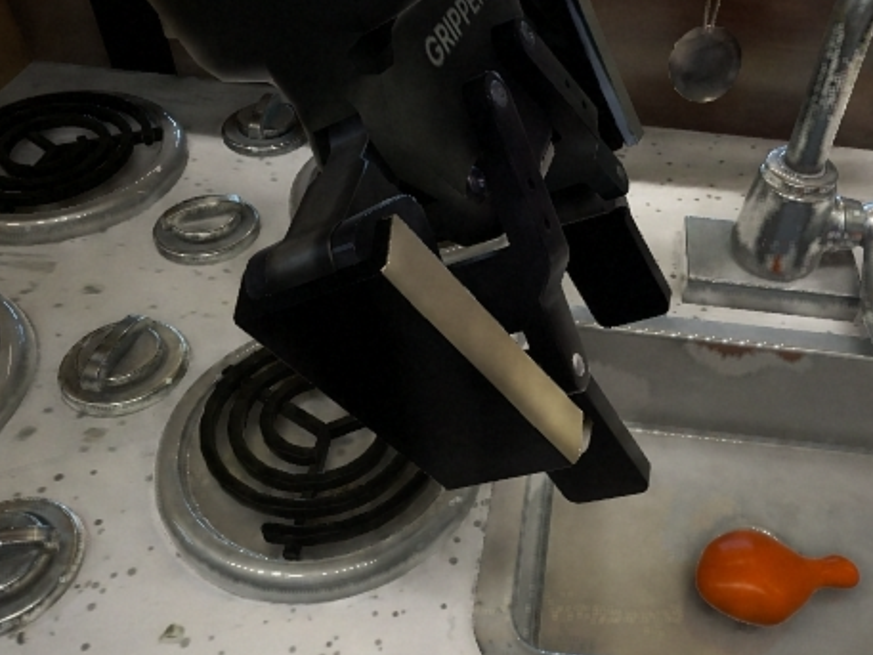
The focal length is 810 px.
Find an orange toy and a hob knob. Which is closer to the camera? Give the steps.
Orange toy: pixel (776, 587), depth ≈ 35.4 cm
Hob knob: pixel (276, 111), depth ≈ 49.9 cm
Compare the depths: 35.4 < 49.9
Answer: orange toy
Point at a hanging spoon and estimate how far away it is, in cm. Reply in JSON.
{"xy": [696, 58], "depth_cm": 44.0}
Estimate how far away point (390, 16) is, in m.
0.13
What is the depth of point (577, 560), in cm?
38.8
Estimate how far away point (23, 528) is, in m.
0.29
